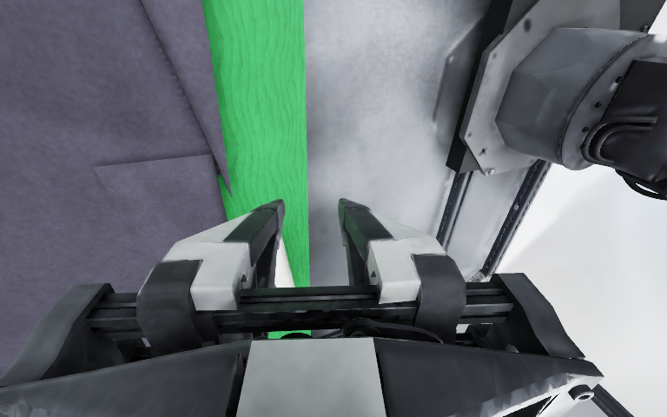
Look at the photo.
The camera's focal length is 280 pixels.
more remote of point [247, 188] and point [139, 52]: point [247, 188]
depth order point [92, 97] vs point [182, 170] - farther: point [182, 170]
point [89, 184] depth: 171 mm
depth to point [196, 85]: 160 mm
